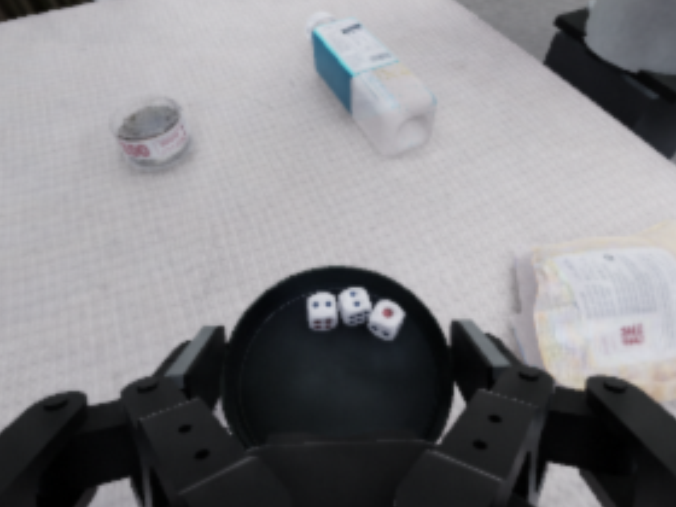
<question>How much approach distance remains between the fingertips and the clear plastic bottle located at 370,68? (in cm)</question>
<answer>~22.1 centimeters</answer>
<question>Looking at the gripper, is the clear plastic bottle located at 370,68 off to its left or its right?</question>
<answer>right</answer>
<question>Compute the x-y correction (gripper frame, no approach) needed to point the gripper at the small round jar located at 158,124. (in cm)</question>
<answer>left 14.7 centimeters, up 9.8 centimeters</answer>
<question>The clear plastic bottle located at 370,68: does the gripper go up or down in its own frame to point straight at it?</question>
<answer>up</answer>
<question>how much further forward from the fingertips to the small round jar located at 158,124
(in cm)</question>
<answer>~20.5 centimeters</answer>
